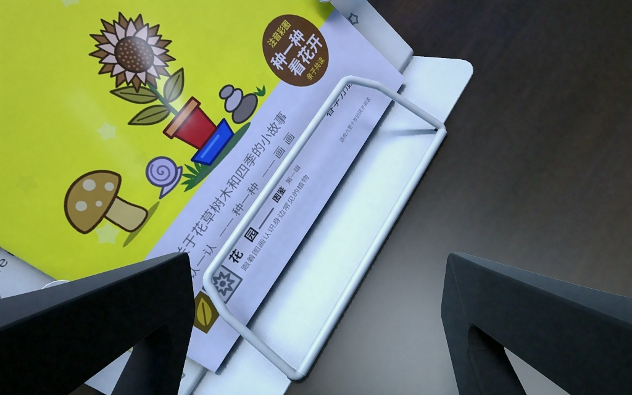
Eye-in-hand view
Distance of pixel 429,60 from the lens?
9.0 inches
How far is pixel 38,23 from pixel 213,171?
3.1 inches
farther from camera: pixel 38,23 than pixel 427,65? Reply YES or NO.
NO
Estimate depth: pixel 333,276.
7.1 inches
